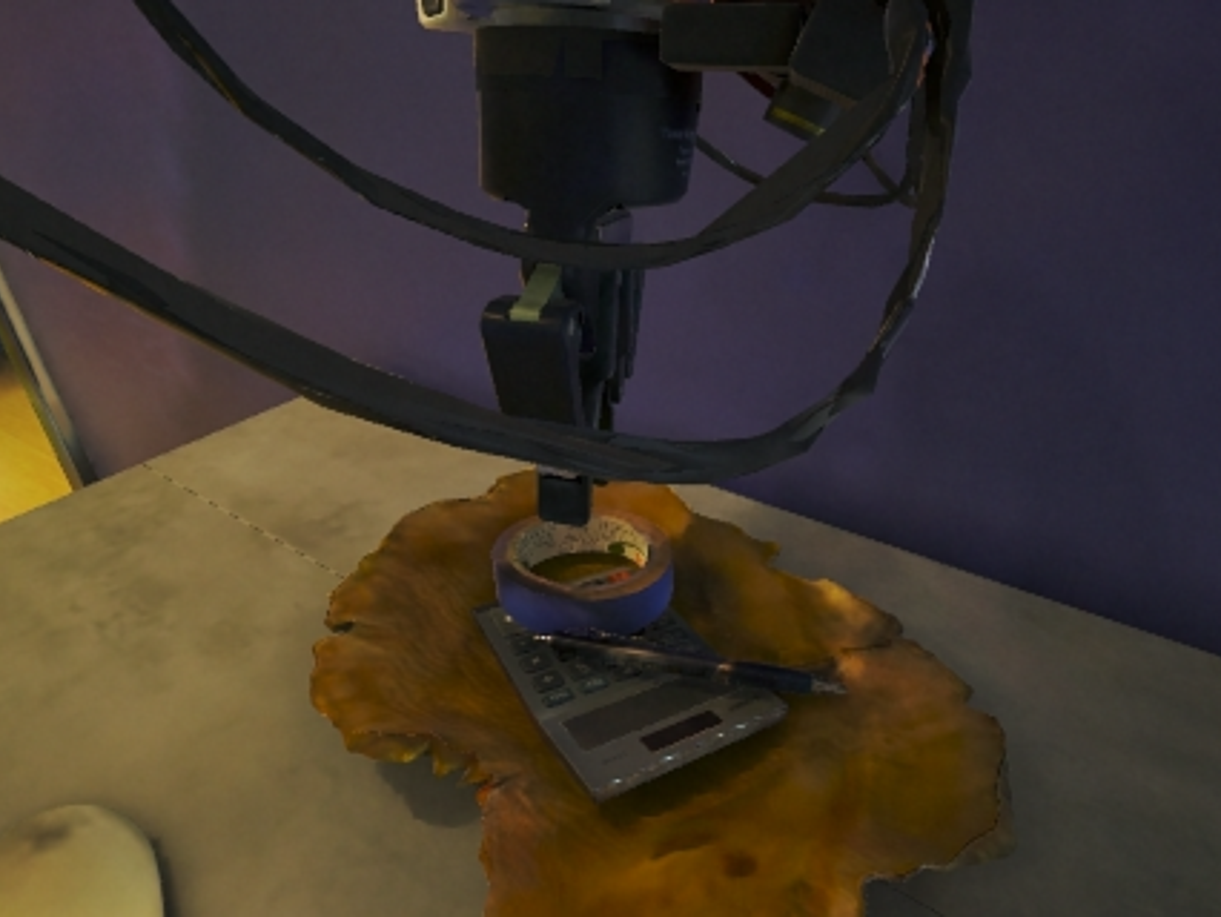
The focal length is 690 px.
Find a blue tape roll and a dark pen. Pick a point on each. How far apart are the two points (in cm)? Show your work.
Blue tape roll: at (623, 597), depth ≈ 33.1 cm
Dark pen: at (574, 640), depth ≈ 32.6 cm
Difference in the image plane ≈ 3.0 cm
Depth difference = 33.1 - 32.6 = 0.5 cm
Total distance = sqrt(difference in the image plane^2 + depth difference^2) = sqrt(3.0^2 + 0.5^2) = 3.0 cm
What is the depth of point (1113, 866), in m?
0.281
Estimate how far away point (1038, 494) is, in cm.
40.5
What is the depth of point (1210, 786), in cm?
31.1
